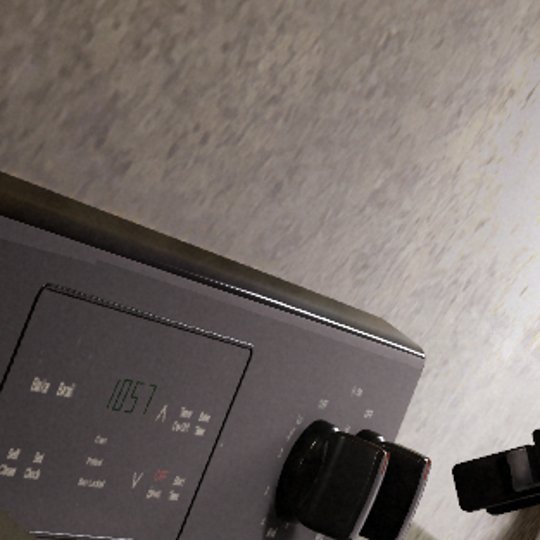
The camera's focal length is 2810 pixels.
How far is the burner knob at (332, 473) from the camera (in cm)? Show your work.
True span ≈ 4.6 cm
Edge pixels: (308, 527), (350, 435)
Apparent span = √((350 - 308)² + (527 - 435)²) = 101 px
Depth = focal length × true span / apparent span = 2810 × 4.6 / 101 = 128.0 cm
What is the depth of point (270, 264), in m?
1.43
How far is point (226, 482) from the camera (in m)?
1.22
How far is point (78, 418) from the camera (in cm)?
104.2
